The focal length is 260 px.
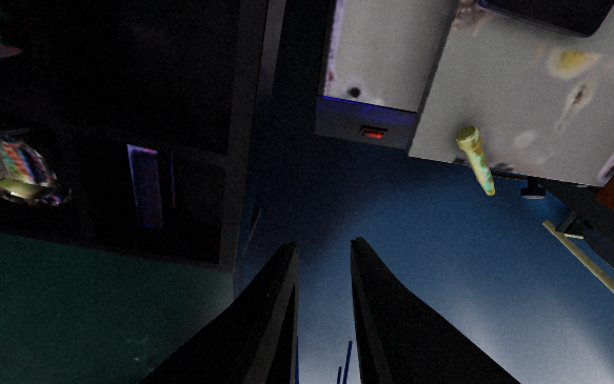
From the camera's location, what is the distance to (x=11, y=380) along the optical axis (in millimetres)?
329

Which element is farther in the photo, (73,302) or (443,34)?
(73,302)

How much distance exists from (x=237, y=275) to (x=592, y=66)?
26.3 cm

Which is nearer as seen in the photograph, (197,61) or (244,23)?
(244,23)

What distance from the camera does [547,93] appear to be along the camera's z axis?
125 millimetres

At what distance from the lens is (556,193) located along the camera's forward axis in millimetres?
439

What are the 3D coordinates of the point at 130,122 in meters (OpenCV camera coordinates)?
(-0.070, -0.030, 0.117)

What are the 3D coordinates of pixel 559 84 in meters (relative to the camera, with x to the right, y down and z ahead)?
(0.146, -0.062, 0.121)

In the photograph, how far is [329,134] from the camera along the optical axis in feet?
0.841

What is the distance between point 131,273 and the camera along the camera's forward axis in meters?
0.211

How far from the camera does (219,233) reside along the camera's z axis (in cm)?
16.8

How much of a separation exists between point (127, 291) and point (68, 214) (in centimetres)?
9.0

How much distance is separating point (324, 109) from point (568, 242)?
1.247 m

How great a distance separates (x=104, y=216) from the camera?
0.149 m

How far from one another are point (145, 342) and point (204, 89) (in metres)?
0.249

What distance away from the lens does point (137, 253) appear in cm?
15.2
